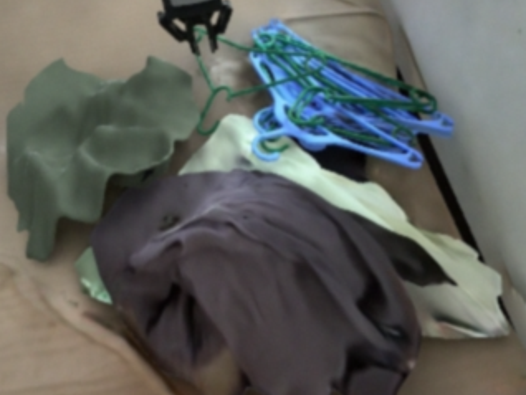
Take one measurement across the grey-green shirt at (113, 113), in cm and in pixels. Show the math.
True span ≈ 37.8 cm
Endpoints: (6, 193), (178, 66)
Span in the image = √((178 - 6)² + (193 - 66)²) = 214 px
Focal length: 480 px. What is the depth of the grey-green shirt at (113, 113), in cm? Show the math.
Distance = focal length × true span / span in the image = 480 × 37.8 / 214 = 84.8 cm
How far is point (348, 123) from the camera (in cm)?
88.7
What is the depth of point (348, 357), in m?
0.62
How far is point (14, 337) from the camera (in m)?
0.71
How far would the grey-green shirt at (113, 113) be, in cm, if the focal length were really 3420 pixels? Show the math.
Distance = focal length × true span / span in the image = 3420 × 37.8 / 214 = 604.1 cm
